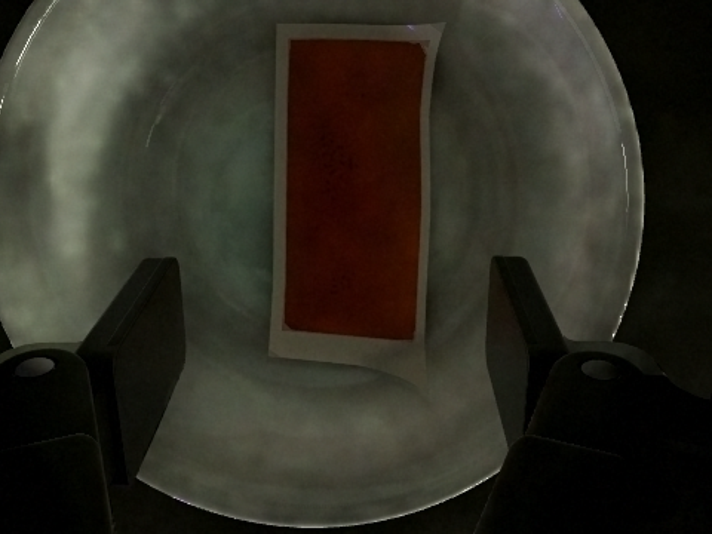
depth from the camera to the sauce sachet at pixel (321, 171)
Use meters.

0.173

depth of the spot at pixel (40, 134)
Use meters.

0.144

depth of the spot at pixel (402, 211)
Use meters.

0.176

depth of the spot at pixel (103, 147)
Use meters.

0.166

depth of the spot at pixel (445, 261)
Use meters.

0.184

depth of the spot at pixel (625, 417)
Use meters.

0.085

